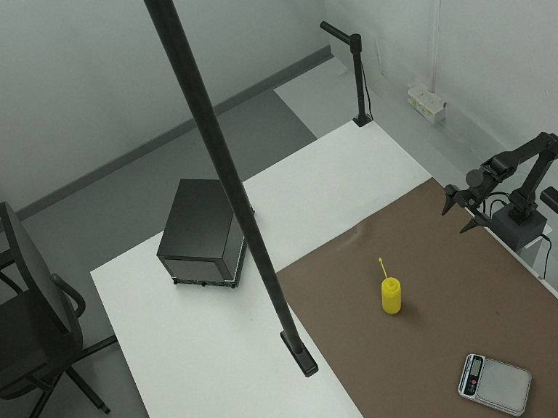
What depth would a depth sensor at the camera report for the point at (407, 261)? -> roughly 2.17 metres
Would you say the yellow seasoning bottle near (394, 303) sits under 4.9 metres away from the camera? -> yes
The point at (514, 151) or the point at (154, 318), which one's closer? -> the point at (514, 151)
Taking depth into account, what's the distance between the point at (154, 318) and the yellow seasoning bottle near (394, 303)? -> roughly 0.93 metres
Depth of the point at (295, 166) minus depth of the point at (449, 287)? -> roughly 0.46 metres
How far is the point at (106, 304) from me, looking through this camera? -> roughly 2.30 metres
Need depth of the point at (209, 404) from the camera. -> roughly 1.99 metres
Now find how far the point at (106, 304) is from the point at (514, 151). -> roughly 1.64 metres
